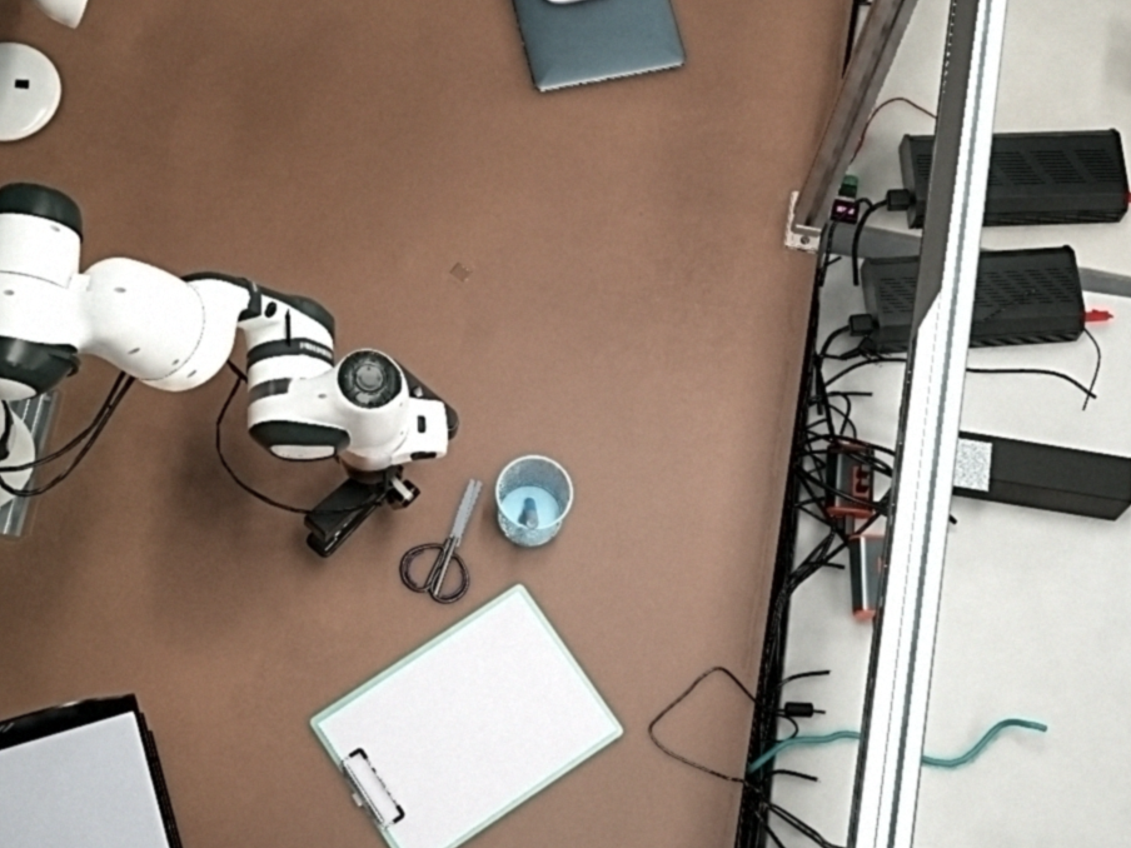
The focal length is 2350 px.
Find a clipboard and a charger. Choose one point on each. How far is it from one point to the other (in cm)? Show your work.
Clipboard: pixel (539, 718), depth ≈ 285.4 cm
Charger: pixel (1080, 183), depth ≈ 310.8 cm
Gap across the image ≈ 97.8 cm
Depth gap = 310.8 - 285.4 = 25.4 cm
Straight-line distance = √(gap across the image² + depth gap²) = √(97.8² + 25.4²) = 101.0 cm
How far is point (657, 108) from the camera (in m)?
3.17
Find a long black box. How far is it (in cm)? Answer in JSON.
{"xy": [1101, 493], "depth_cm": 292.2}
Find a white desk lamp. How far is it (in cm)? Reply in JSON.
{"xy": [9, 104], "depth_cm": 309.9}
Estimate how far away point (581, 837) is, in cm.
281.0
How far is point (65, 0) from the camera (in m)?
2.80
